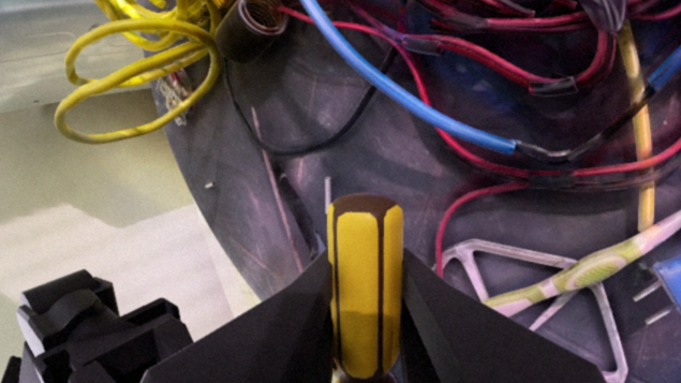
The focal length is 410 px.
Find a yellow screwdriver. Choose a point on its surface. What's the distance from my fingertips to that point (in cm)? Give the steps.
Where the fingertips would meet: at (366, 265), depth: about 11.9 cm
Yellow screwdriver: at (354, 233), depth: about 9.3 cm
Forward = object depth - fingertip depth = 9.3 - 11.9 = -2.6 cm
Right of the fingertips: about -0.3 cm
Down from the fingertips: about -1.3 cm
Distance = sqrt(forward^2 + right^2 + down^2) = sqrt((-2.6)^2 + (-0.3)^2 + (-1.3)^2) = 2.9 cm
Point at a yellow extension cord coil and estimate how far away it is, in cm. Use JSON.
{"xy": [126, 21], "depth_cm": 22.3}
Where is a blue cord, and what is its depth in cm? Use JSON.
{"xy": [494, 143], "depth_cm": 16.8}
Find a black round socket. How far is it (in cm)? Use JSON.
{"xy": [238, 45], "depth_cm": 25.3}
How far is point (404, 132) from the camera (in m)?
0.230
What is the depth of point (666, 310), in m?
0.137
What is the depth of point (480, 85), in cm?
19.5
